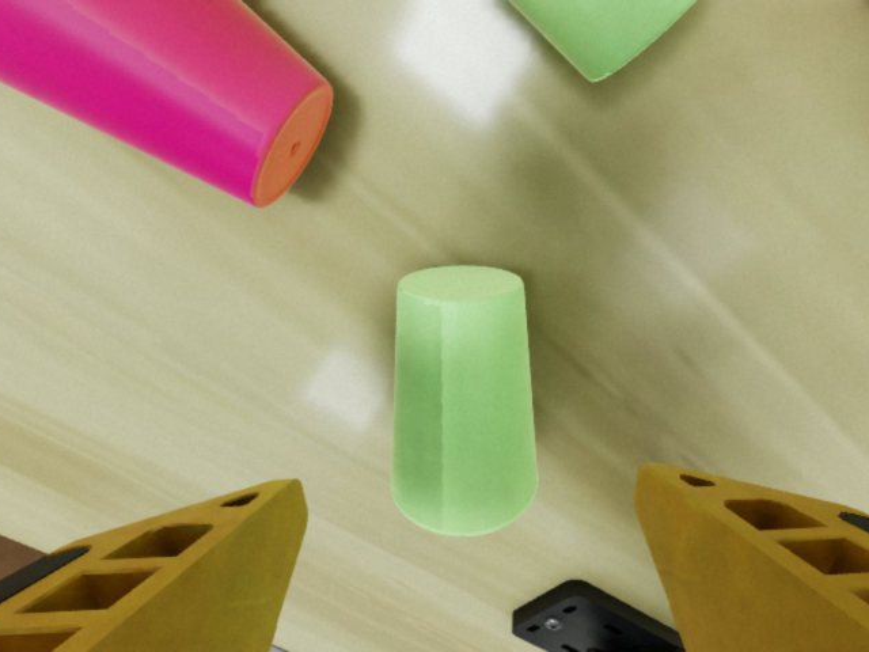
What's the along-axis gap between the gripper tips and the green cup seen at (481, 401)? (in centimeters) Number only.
3.1
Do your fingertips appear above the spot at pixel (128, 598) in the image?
yes
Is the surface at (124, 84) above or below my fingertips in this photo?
above
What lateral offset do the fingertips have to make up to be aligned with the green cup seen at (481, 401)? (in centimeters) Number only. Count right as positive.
+0.4
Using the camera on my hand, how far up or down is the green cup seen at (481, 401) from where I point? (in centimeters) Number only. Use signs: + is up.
+0.4
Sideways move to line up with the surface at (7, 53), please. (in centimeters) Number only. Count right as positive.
-9.7
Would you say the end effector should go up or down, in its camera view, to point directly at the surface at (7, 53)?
up
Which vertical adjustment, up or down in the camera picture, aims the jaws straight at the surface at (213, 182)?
up
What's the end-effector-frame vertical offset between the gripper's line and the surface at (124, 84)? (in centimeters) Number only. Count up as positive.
+8.8
